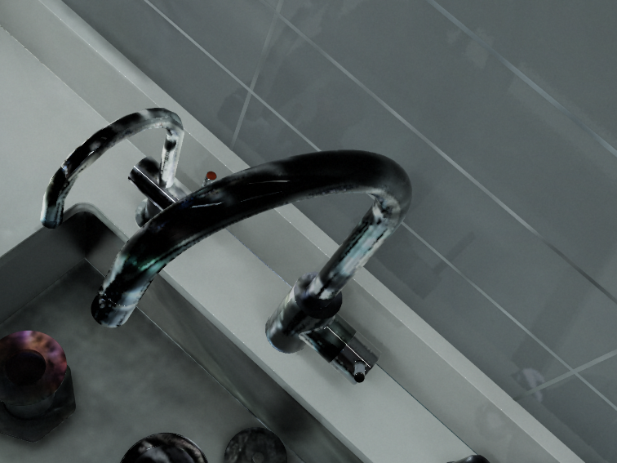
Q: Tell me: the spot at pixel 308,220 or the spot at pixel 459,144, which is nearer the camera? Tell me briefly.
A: Looks like the spot at pixel 459,144.
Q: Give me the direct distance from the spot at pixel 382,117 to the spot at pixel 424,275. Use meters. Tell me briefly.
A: About 0.176m.
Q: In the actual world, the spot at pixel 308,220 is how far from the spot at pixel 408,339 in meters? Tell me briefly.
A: Somewhere around 0.168m.
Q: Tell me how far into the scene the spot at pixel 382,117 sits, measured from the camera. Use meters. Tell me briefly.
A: 0.556m or so.
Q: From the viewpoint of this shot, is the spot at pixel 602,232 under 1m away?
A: Yes
